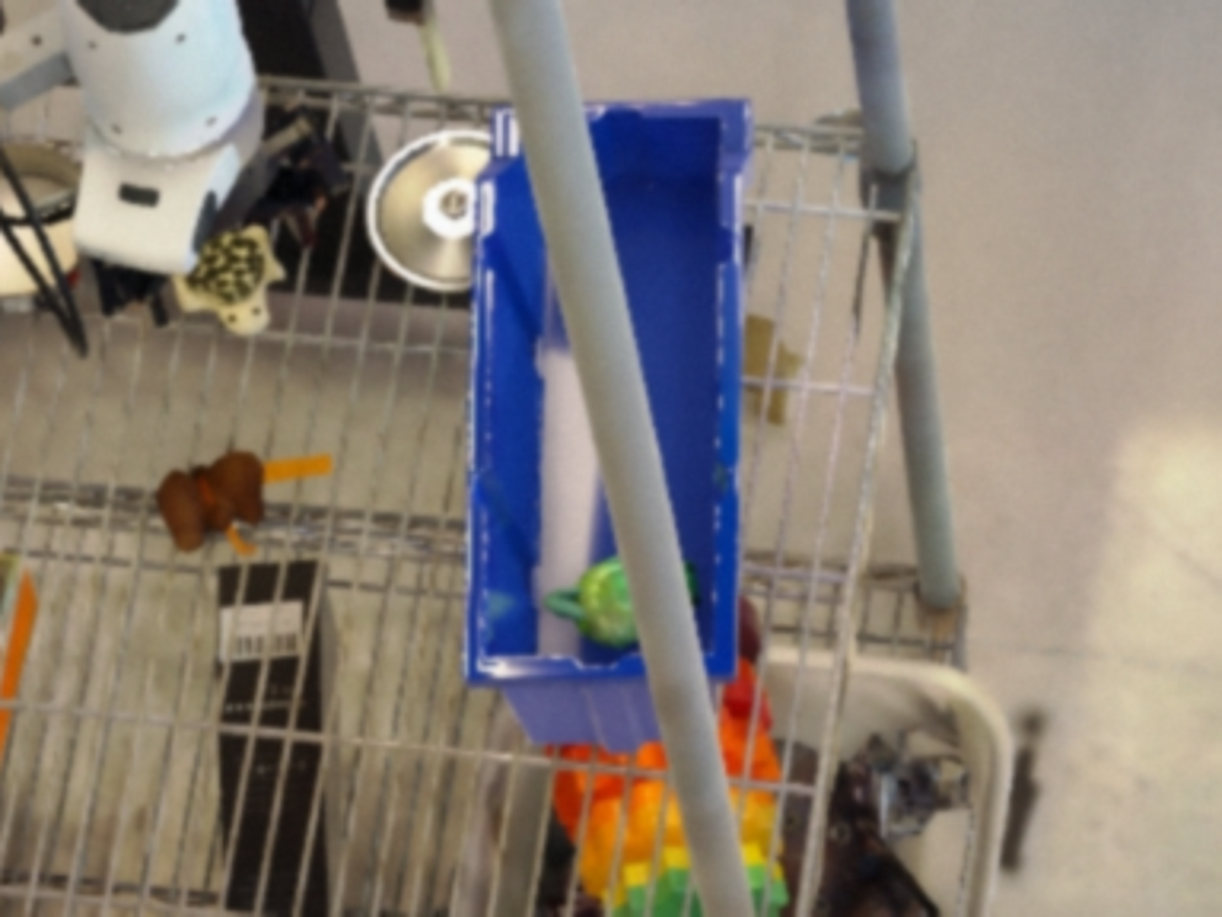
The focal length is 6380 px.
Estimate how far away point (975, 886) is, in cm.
373.4
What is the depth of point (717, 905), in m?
3.032
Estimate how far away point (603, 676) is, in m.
3.167
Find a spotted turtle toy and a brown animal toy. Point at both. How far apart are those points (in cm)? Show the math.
Spotted turtle toy: pixel (249, 265), depth ≈ 341.4 cm
Brown animal toy: pixel (237, 495), depth ≈ 336.6 cm
Offset in the image plane ≈ 12.2 cm
Depth offset = 341.4 - 336.6 = 4.8 cm
Total distance = √(offset in the image plane² + depth offset²) = √(12.2² + 4.8²) = 13.1 cm
